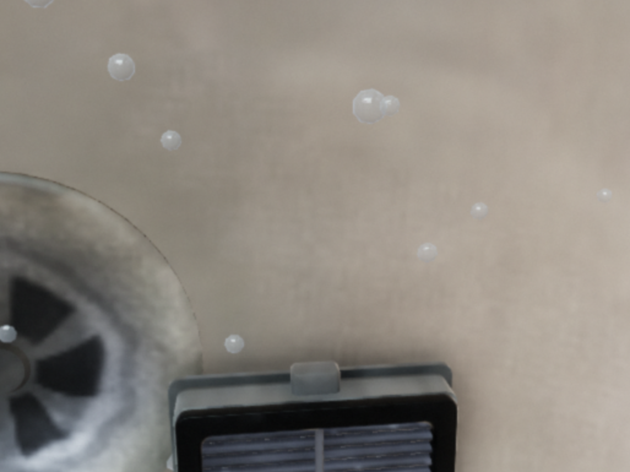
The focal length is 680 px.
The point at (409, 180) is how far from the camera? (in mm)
115
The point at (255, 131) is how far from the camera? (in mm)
112
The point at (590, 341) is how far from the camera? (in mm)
118
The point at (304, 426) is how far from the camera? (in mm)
109
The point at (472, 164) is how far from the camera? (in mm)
115
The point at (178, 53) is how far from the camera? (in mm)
108
